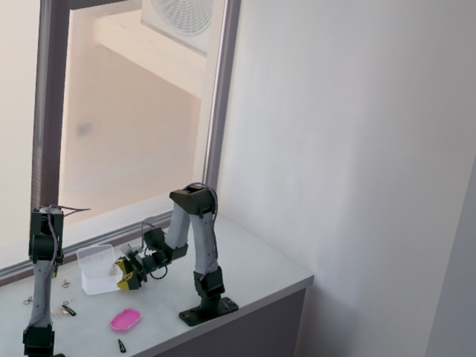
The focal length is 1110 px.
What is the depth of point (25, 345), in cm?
313.6
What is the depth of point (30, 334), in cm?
312.3
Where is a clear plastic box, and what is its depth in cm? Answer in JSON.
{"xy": [91, 260], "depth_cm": 361.0}
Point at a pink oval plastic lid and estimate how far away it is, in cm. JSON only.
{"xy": [125, 317], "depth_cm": 347.9}
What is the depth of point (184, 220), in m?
3.513
